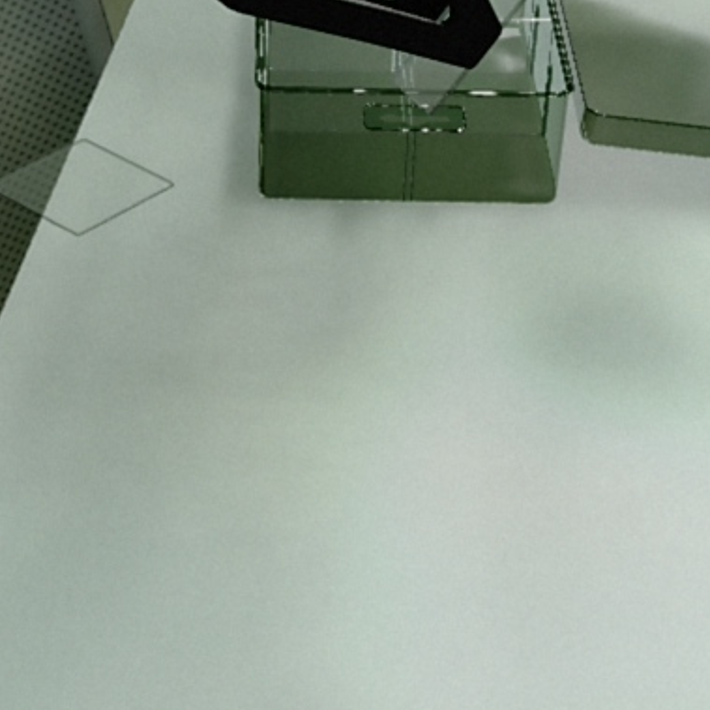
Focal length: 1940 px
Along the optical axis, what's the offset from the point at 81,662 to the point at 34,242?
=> By about 17.2 cm.
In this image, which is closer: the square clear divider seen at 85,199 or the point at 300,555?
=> It's the point at 300,555.
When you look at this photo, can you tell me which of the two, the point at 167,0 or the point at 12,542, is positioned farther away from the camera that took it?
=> It would be the point at 167,0.
